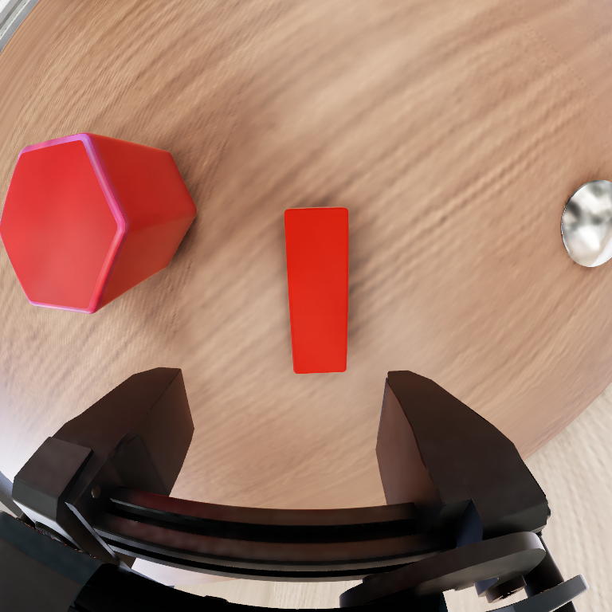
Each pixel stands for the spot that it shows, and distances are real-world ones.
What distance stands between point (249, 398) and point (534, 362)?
4.69 inches

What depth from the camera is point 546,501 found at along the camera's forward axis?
0.028 meters

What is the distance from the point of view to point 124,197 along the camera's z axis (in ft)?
0.154

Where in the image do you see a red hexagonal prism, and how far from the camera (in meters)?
(92, 229), 0.045 meters

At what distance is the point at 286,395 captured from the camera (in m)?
0.106

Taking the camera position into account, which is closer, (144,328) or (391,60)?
(391,60)

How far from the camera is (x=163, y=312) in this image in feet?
0.311

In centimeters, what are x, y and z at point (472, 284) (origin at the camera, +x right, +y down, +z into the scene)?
(5.6, -0.7, 9.2)

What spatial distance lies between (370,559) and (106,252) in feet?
0.218

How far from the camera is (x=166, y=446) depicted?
6.1cm

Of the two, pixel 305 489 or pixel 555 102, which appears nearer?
pixel 555 102

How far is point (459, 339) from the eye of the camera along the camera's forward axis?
0.099m

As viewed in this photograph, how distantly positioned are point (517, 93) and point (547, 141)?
0.066ft

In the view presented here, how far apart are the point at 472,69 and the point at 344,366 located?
0.346ft

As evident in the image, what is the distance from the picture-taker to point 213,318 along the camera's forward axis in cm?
9.6

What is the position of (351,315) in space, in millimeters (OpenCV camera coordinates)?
(14, 3, 96)

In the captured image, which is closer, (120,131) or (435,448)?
(435,448)

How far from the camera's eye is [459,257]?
0.292 ft
